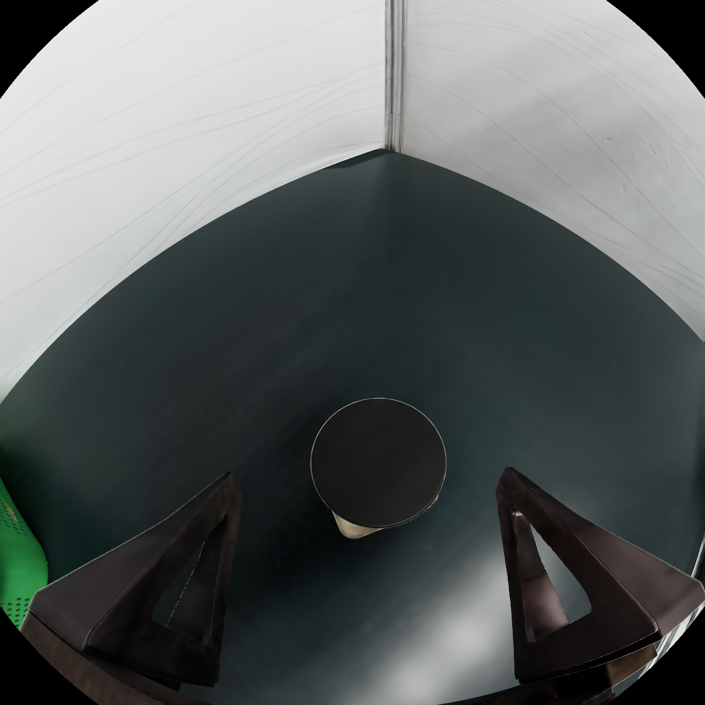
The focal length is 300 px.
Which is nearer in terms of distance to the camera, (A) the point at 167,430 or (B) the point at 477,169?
(A) the point at 167,430

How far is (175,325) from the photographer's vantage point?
25.7 cm

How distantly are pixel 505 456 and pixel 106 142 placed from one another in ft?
1.630

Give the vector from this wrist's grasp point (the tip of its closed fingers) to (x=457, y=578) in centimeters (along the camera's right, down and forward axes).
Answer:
(5.9, 9.5, 5.0)

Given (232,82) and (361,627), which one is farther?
(232,82)

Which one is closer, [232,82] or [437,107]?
[232,82]

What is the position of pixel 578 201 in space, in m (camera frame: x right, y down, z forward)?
(0.365, -0.244, 0.342)

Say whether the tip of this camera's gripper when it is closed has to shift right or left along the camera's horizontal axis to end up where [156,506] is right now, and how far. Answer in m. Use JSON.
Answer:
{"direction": "left", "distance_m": 0.151}

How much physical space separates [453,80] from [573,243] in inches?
13.47

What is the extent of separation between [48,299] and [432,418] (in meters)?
0.470

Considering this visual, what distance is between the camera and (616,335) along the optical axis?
239mm

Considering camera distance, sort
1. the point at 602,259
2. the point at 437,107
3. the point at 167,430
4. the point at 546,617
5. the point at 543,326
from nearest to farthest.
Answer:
the point at 546,617, the point at 167,430, the point at 543,326, the point at 602,259, the point at 437,107

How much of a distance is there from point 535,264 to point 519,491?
0.308 meters

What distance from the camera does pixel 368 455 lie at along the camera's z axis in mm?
86

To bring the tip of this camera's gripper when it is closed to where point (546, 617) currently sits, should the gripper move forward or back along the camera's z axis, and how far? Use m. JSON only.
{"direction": "back", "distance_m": 0.039}

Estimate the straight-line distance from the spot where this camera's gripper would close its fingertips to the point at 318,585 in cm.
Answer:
11.3

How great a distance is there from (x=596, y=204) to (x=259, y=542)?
0.592 m

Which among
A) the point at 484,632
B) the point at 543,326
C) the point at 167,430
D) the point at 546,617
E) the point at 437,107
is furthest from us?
the point at 437,107

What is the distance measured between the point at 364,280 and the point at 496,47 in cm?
45.1

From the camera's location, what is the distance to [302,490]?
179 mm

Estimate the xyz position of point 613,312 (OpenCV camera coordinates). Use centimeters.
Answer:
(30.8, -4.8, 25.7)

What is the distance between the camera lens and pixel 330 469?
8.4cm

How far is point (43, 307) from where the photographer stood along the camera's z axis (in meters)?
0.240

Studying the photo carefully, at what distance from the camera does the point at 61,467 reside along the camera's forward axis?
173 mm

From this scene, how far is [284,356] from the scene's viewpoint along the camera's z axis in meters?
0.235

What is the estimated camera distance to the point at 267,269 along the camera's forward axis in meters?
0.293

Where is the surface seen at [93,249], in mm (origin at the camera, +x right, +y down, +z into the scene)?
(-331, -131, 265)
